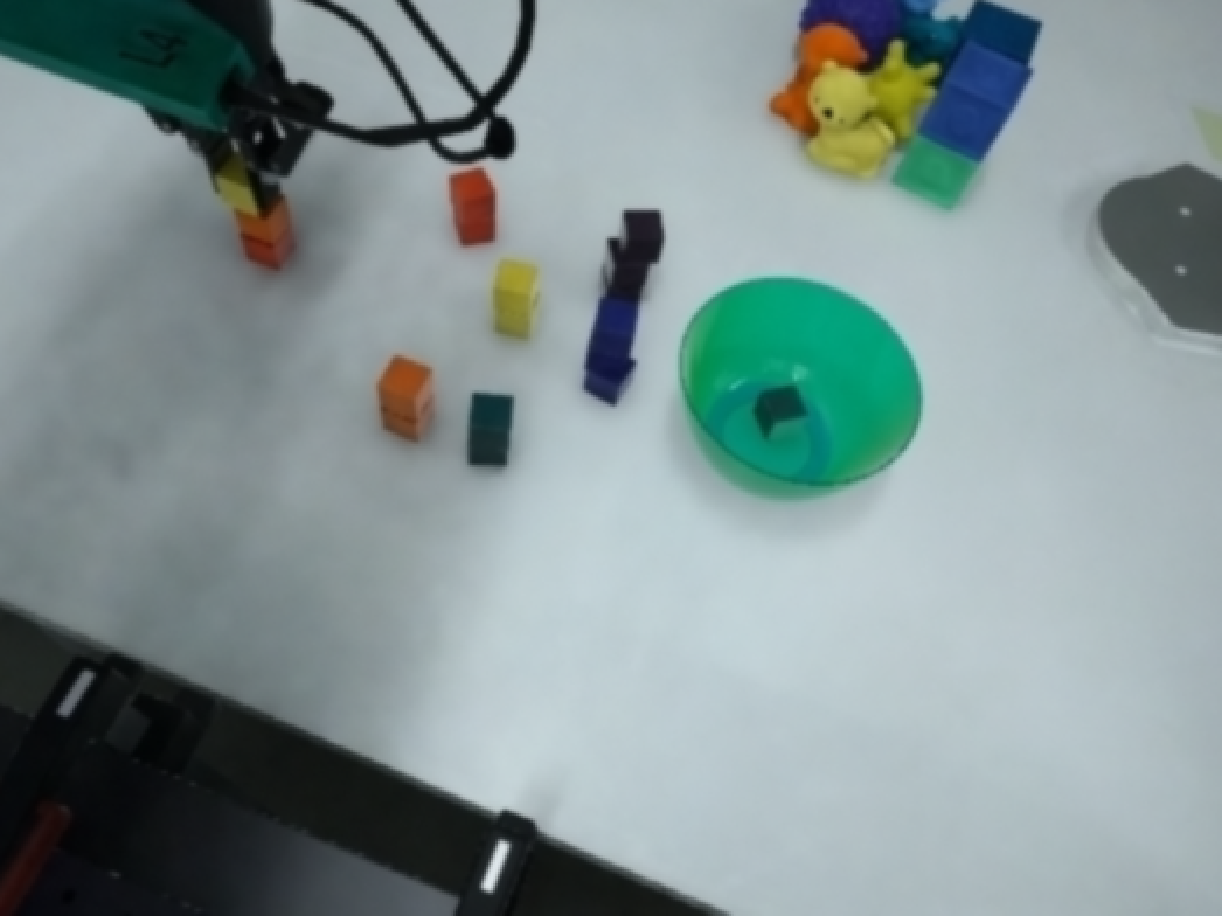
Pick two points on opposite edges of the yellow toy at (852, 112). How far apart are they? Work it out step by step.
Actual span ~ 7.3 cm
Opposite edges: (831, 168), (865, 82)
Span in the image = sqrt((865 - 831)**2 + (168 - 82)**2) = 92 px
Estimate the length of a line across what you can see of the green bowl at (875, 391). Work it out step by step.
Actual span ~ 14.9 cm
Opposite edges: (680, 390), (920, 390)
Span in the image = 920 - 680 = 240 px
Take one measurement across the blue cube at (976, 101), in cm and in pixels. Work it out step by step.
Actual span ~ 5.4 cm
Opposite edges: (941, 84), (1009, 118)
Span in the image = sqrt((1009 - 941)**2 + (118 - 84)**2) = 76 px
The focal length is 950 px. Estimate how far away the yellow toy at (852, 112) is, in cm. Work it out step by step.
Depth = focal length * actual span / span in the image = 950 * 7.3 / 92 = 75.4 cm
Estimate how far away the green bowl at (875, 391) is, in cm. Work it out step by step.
Depth = focal length * actual span / span in the image = 950 * 14.9 / 240 = 59.0 cm
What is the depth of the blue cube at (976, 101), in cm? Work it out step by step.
Depth = focal length * actual span / span in the image = 950 * 5.4 / 76 = 67.5 cm
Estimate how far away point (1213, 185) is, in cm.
79.6
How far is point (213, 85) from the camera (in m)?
0.416
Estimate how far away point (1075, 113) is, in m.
0.856
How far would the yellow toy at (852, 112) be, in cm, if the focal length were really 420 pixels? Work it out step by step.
Depth = focal length * actual span / span in the image = 420 * 7.3 / 92 = 33.3 cm
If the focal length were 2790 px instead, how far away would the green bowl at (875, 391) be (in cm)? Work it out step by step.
Depth = focal length * actual span / span in the image = 2790 * 14.9 / 240 = 173.2 cm
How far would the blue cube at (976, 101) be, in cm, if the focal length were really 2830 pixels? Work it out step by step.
Depth = focal length * actual span / span in the image = 2830 * 5.4 / 76 = 201.1 cm
